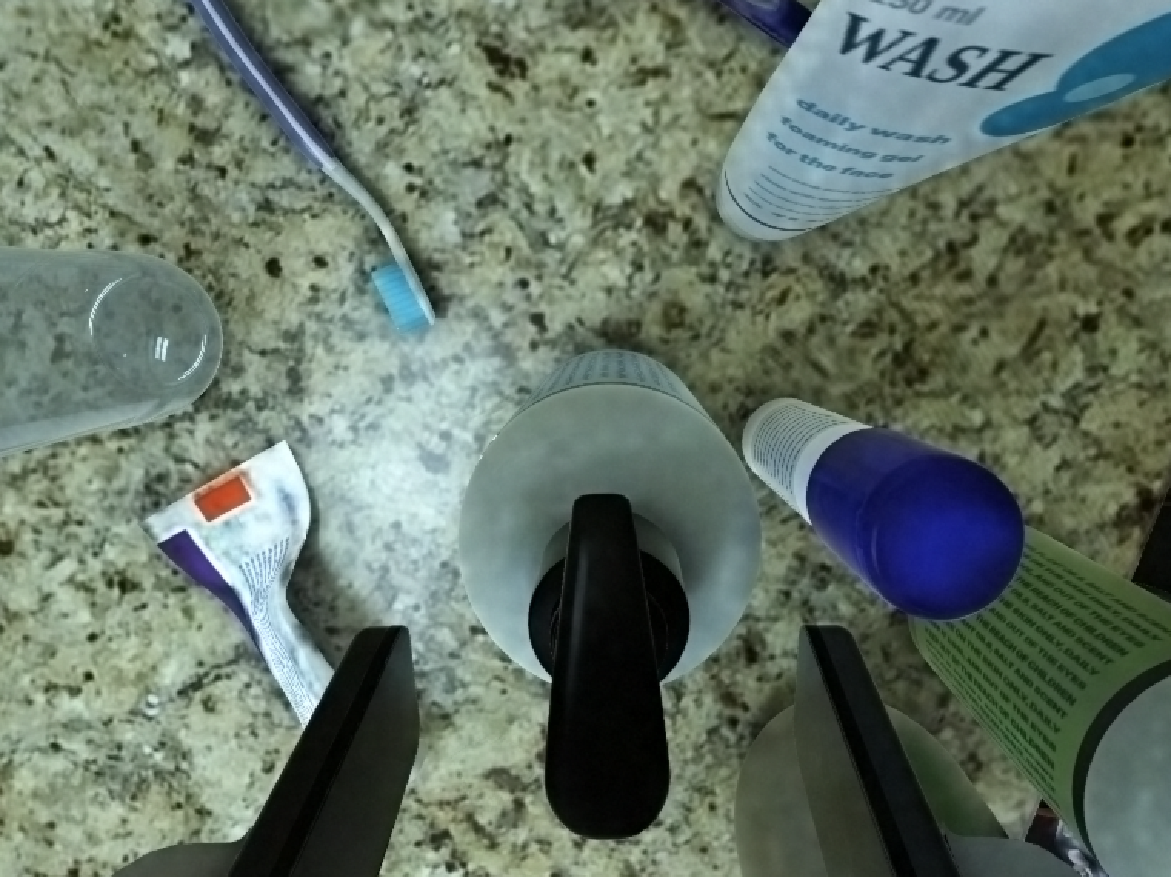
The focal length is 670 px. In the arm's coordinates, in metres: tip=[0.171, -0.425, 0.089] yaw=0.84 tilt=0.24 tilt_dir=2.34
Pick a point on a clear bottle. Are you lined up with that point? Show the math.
Clear bottle: at (51, 373)
Where the gripper would land: (607, 629)
Gap right in the picture ≈ -0.143 m
Gap up in the picture ≈ 0.032 m
Picture right, in the arm's axes = (cos(yaw), sin(yaw)) = (cos(0.84), sin(0.84)) = (0.667, 0.745)
Picture up, in the arm's axes = (-sin(yaw), cos(yaw)) = (-0.745, 0.667)
Move = gap right · picture right + gap up · picture up = -0.143 · (0.667, 0.745) + 0.032 · (-0.745, 0.667) = (-0.119, -0.085) m
Target = tip + move = (0.171, -0.425) + (-0.119, -0.085) = (0.052, -0.510) m
Distance to move = √((-0.119)² + (-0.085)²) = 0.146 m
Lined up (within 0.02 m)? 0.146 ≥ 0.02, so no
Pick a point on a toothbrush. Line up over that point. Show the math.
Toothbrush: at (405, 311)
Where the gripper would land: (607, 629)
Gap right in the picture ≈ -0.074 m
Gap up in the picture ≈ 0.047 m
Picture right, in the arm's axes = (cos(yaw), sin(yaw)) = (cos(0.84), sin(0.84)) = (0.667, 0.745)
Picture up, in the arm's axes = (-sin(yaw), cos(yaw)) = (-0.745, 0.667)
Move = gap right · picture right + gap up · picture up = -0.074 · (0.667, 0.745) + 0.047 · (-0.745, 0.667) = (-0.084, -0.024) m
Target = tip + move = (0.171, -0.425) + (-0.084, -0.024) = (0.087, -0.449) m
Distance to move = √((-0.084)² + (-0.024)²) = 0.087 m
Lined up to begin with (within 0.02 m)? 0.087 ≥ 0.02, so no
